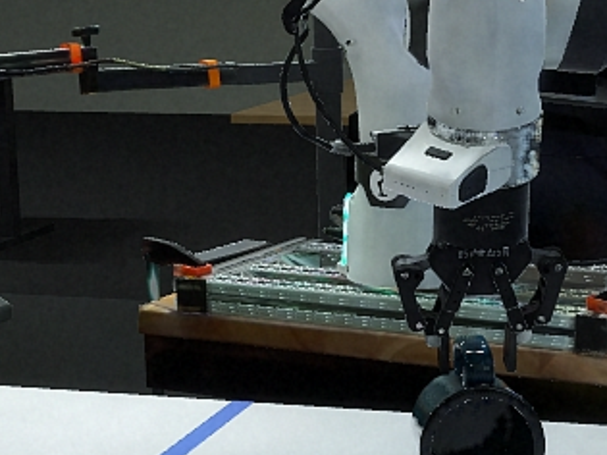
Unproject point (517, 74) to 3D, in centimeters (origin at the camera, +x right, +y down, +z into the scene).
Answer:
(15.6, -11.2, 117.2)

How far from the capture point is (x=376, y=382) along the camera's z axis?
5.592ft

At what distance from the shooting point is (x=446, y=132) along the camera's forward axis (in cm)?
120.1

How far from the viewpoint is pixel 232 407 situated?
5.324 ft

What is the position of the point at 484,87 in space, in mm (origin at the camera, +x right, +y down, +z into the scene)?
(132, -102, 1174)

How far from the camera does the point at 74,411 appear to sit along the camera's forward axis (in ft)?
5.330

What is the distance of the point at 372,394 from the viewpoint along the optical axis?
5.607ft

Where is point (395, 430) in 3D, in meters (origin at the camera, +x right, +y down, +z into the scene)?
(0.088, 0.195, 1.531)

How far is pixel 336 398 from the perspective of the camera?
1.733 meters

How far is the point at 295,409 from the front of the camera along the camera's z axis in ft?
5.284

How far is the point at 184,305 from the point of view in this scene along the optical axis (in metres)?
1.795

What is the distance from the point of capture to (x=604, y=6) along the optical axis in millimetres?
1234
